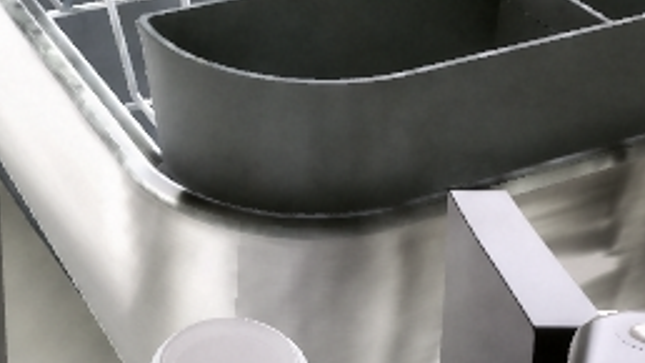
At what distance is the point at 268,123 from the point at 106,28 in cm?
31.9

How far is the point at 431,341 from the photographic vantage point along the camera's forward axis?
31.1 cm

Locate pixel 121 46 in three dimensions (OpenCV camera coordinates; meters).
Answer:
(-0.076, -0.051, 0.466)

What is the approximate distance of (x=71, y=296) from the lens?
0.442 m

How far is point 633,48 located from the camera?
30.0 centimetres

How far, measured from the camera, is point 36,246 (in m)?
0.465

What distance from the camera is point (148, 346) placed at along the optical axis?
31.6 centimetres

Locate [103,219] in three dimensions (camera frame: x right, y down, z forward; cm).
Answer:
(-5.7, 1.0, 32.3)

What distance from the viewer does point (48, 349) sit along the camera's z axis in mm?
418

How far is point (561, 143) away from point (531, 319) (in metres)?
0.205

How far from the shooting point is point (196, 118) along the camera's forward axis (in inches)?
11.00

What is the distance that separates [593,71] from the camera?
298 mm

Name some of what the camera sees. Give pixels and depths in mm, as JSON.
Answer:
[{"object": "dish rack", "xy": [183, 36], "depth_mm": 293}]

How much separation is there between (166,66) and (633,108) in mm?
116
